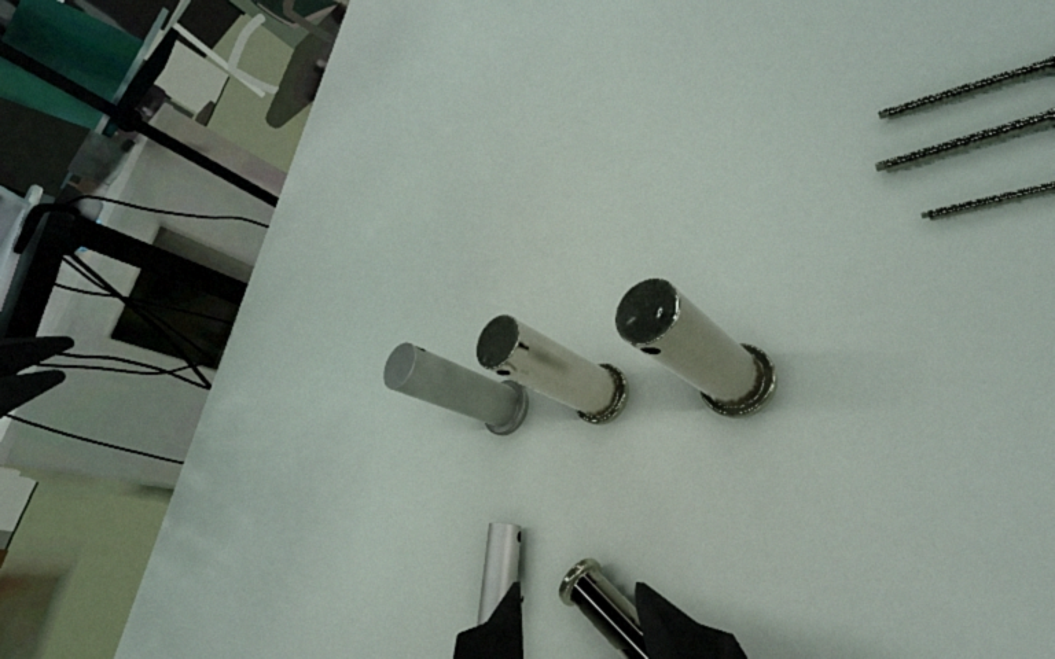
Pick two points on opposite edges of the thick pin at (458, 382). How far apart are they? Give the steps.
Physical size ≈ 1.9 cm
Opposite edges: (447, 409), (465, 367)
Size in the image = √((465 − 447)² + (409 − 367)²) = 46 px
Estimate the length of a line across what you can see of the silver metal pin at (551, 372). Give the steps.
Physical size ≈ 1.9 cm
Opposite edges: (541, 393), (565, 346)
Size in the image = √((565 − 541)² + (393 − 346)²) = 53 px
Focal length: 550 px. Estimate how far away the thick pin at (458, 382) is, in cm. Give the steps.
Distance = focal length × physical size ÷ size in the image = 550 × 1.9 ÷ 46 = 22.7 cm
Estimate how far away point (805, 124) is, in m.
0.210
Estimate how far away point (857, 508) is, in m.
0.154
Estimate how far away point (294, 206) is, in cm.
57.1
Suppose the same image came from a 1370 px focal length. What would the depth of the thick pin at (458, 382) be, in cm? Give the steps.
Distance = focal length × physical size ÷ size in the image = 1370 × 1.9 ÷ 46 = 56.6 cm
